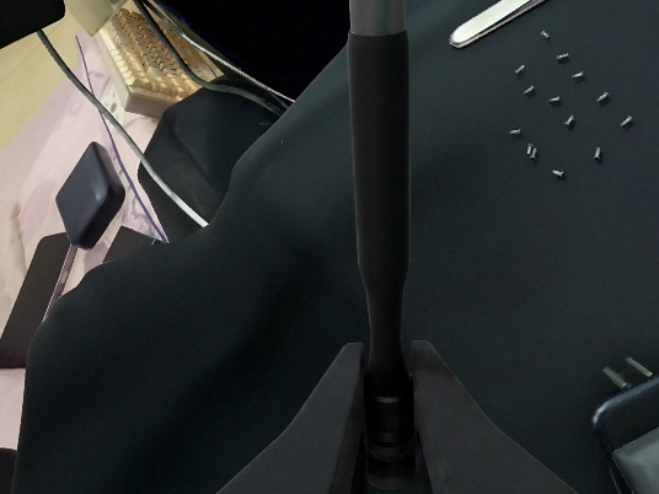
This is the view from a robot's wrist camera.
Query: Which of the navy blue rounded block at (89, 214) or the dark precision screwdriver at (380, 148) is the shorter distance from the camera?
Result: dark precision screwdriver
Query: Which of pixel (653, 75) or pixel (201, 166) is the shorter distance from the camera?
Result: pixel (653, 75)
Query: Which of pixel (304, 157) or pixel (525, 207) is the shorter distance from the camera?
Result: pixel (525, 207)
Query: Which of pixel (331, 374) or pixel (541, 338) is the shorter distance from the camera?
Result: pixel (331, 374)
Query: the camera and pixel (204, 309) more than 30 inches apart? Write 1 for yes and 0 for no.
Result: 0
